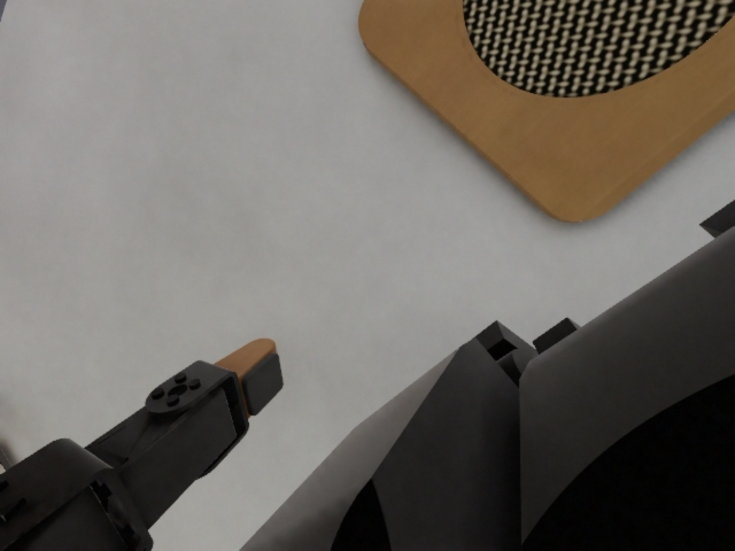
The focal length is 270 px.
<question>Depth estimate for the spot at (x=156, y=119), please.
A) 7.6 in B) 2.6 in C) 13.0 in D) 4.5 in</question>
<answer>A)</answer>
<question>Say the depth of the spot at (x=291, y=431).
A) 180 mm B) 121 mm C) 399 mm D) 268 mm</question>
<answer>A)</answer>
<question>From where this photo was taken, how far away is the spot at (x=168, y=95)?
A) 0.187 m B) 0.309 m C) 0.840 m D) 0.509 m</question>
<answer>A)</answer>
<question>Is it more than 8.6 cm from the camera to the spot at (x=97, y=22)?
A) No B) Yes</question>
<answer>B)</answer>
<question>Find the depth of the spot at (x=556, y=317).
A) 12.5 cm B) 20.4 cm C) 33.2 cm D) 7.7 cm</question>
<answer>A)</answer>
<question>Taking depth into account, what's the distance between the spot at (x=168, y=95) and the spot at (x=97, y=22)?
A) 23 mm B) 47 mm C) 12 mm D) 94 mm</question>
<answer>D)</answer>
